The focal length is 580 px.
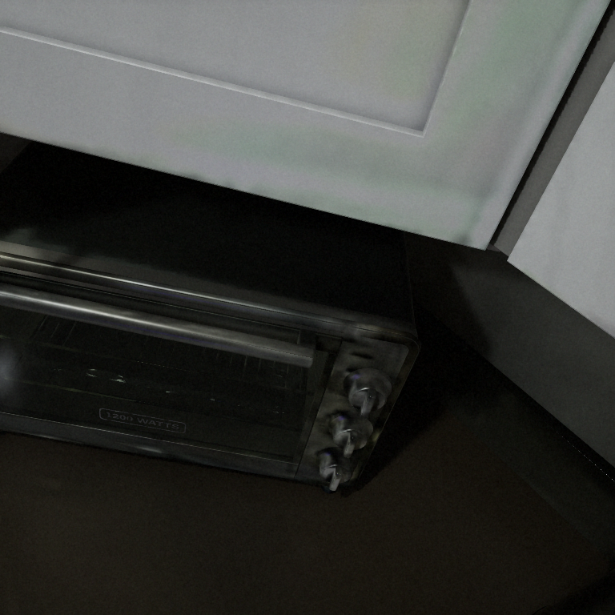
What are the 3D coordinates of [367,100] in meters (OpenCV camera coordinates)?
(0.031, -0.105, 0.297)

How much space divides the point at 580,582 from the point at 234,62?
692 millimetres

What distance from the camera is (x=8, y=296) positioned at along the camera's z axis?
1.512ft

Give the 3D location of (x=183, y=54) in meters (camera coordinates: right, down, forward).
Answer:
(-0.062, -0.127, 0.292)

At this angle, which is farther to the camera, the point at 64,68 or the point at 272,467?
the point at 272,467

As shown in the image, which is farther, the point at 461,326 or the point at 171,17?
the point at 461,326

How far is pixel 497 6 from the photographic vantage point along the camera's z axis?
0.257 metres

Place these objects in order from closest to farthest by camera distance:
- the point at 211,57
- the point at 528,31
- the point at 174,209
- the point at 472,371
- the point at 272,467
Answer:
the point at 528,31 < the point at 211,57 < the point at 174,209 < the point at 272,467 < the point at 472,371

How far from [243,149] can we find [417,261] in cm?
54.8

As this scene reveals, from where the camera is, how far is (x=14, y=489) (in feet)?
2.064

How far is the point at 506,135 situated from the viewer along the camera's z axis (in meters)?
0.293

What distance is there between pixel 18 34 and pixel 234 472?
53.0 cm

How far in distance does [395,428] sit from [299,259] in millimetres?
333

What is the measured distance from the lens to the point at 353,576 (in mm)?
634

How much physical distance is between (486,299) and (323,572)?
0.387 meters

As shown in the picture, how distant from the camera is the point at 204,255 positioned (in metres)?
0.551

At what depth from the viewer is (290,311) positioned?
0.513 meters

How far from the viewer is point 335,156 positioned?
0.311 m

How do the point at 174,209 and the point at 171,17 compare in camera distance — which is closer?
the point at 171,17

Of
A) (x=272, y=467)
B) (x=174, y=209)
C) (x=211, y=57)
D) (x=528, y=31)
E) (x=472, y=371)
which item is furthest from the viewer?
(x=472, y=371)

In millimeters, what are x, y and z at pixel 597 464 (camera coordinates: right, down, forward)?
(342, 184, 689)

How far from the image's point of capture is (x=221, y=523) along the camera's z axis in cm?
64.9

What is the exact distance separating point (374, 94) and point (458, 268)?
0.514m
